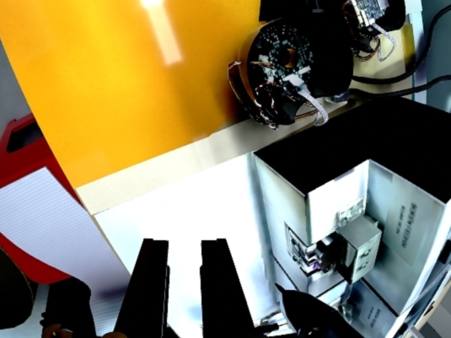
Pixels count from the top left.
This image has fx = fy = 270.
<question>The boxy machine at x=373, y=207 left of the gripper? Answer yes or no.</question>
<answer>No</answer>
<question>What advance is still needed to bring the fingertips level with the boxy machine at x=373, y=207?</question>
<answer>4.6 centimeters</answer>
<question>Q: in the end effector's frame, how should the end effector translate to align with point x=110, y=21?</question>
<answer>Left 5.1 centimeters / up 11.9 centimeters</answer>
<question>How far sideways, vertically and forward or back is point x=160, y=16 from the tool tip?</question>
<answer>Left 1.7 centimeters / up 12.2 centimeters / forward 10.0 centimeters</answer>
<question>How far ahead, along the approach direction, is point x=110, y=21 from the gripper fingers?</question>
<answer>9.2 centimeters</answer>
